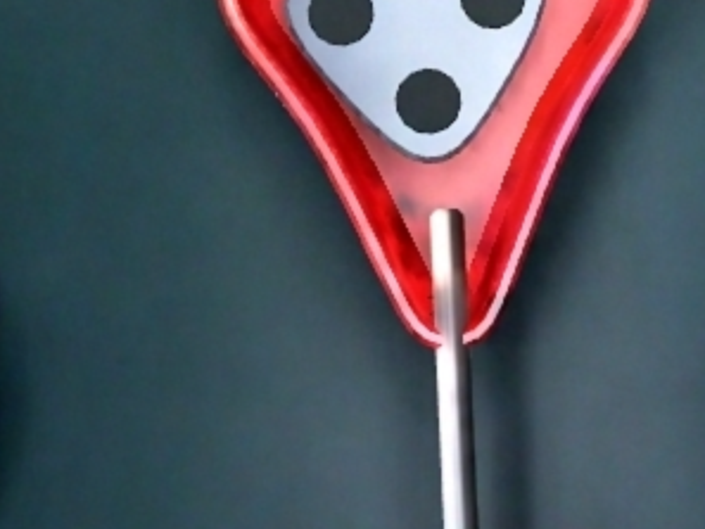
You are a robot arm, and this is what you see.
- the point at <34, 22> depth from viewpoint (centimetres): 16.1
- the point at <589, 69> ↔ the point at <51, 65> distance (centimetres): 5.4
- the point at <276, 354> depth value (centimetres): 15.8
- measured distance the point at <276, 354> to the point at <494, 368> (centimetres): 2.2
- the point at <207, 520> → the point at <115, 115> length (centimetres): 4.1
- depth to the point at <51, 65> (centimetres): 16.1
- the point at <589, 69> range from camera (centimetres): 15.0
